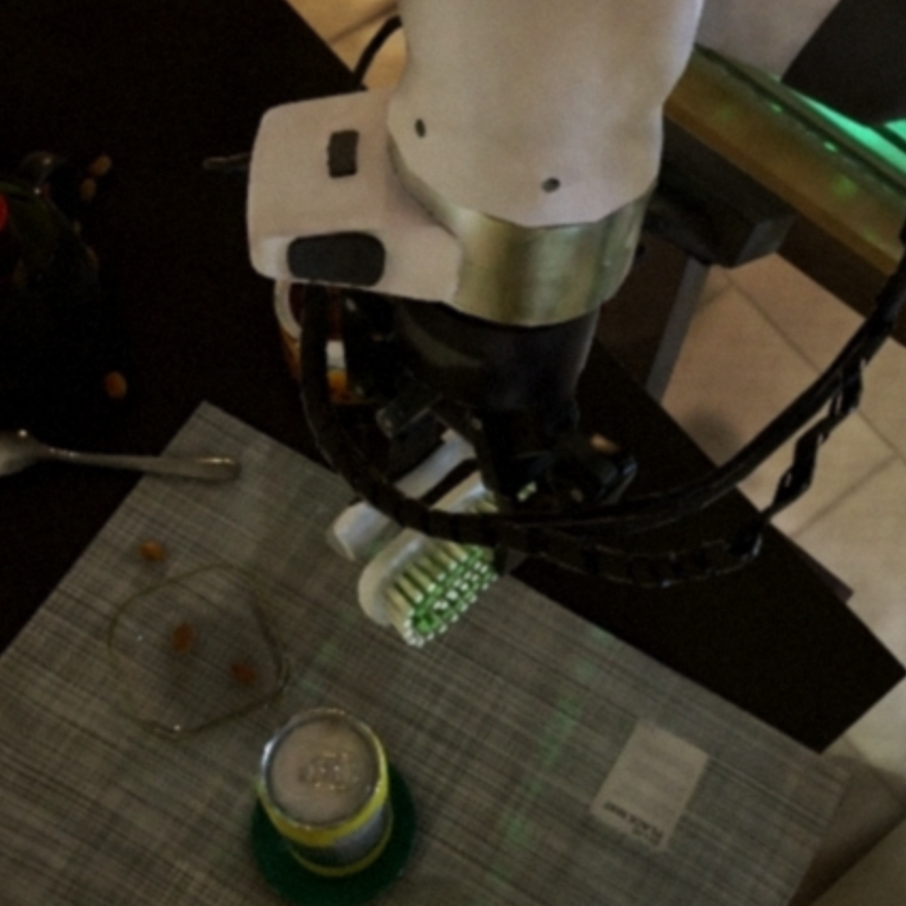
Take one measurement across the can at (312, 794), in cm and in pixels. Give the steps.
Physical span ≈ 5.6 cm
Edge pixels: (261, 801), (388, 785)
Span in pixels = √((388 - 261)² + (801 - 785)²) = 128 px
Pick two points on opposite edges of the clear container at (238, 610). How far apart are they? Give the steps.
Physical span ≈ 9.0 cm
Edge pixels: (117, 687), (279, 619)
Span in pixels = √((279 - 117)² + (687 - 619)²) = 176 px
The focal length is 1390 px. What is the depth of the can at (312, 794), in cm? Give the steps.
Depth = focal length · physical span / span in pixels = 1390 · 5.6 / 128 = 60.8 cm
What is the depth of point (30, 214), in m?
0.816
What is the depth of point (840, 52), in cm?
42.6
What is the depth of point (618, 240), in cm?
44.6
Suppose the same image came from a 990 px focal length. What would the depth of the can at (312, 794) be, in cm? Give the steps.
Depth = focal length · physical span / span in pixels = 990 · 5.6 / 128 = 43.3 cm
